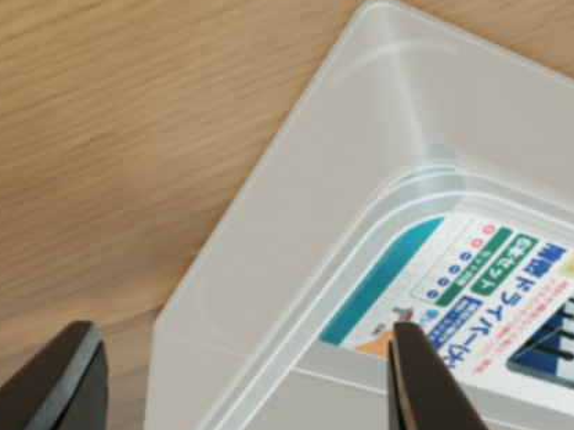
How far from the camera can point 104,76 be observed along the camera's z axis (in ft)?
1.070

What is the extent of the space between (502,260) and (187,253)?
0.351 ft

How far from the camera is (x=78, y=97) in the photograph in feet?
1.084

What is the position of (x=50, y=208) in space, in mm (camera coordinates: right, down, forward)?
(-76, -2, 359)

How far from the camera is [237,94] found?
0.335 metres

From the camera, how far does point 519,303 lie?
14.69 inches

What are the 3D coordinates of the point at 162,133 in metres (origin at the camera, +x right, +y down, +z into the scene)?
(-0.038, -0.025, 0.342)

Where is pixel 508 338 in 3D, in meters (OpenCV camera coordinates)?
(0.079, 0.044, 0.385)

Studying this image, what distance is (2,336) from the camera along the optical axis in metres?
0.399

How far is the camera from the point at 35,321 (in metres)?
0.395

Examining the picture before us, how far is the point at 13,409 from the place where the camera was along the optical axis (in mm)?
114

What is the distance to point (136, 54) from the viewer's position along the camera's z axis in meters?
0.322

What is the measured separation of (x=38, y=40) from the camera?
31.6 cm
